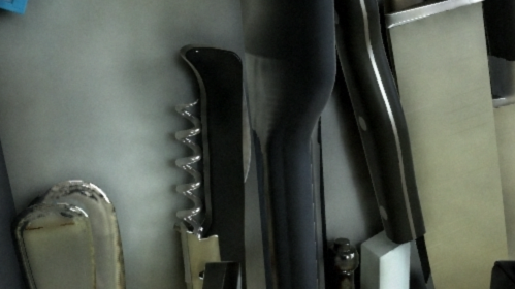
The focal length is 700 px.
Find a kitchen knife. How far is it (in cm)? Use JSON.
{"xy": [359, 5], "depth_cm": 22.7}
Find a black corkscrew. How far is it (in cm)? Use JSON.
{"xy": [220, 180], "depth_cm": 23.8}
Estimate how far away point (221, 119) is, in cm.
23.2
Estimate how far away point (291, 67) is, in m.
0.219
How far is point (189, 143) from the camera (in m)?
0.236
